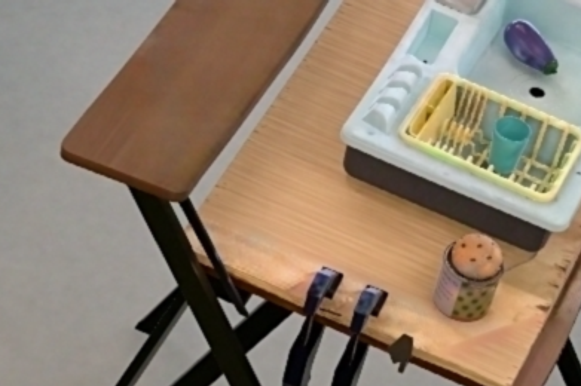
Question: Estimate the real-world distance between the purple eggplant located at (535,52) and the yellow dish rack located at (434,98). Give it in metres. A rough figure will do. Format: JSON
Answer: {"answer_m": 0.2}

Question: With the gripper opened to 0.03 m, will the brown spotted ball located at (486,256) fit between the fingers? Format: JSON
Answer: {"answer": false}

